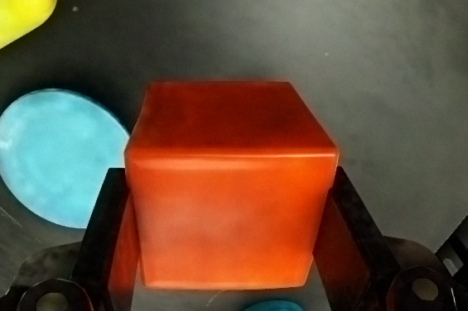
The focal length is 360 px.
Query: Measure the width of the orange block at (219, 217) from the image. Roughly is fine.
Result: About 0.05 meters
